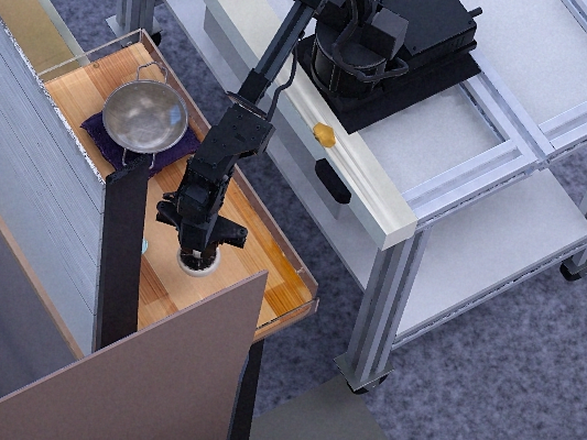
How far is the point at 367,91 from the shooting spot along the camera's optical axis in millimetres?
2533

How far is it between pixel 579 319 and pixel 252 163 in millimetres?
522

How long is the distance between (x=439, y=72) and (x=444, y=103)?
49 mm

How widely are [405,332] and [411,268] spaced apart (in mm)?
210

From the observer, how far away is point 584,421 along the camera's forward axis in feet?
9.784

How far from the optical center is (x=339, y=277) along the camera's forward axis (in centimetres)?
305.0

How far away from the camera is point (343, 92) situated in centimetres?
253.1

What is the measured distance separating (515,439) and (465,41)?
65.5 cm

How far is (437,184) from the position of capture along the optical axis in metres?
2.522

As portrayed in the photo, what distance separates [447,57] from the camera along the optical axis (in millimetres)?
2571

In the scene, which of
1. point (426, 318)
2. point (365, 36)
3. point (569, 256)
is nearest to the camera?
point (365, 36)

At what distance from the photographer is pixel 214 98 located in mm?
3172

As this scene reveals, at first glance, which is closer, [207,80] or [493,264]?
[493,264]

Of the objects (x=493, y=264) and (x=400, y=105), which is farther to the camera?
(x=493, y=264)

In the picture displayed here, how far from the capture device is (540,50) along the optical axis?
8.791 ft

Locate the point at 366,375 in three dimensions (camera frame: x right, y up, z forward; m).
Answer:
(0.097, -0.208, 2.870)

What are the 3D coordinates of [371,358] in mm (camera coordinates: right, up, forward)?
(103, -181, 2821)
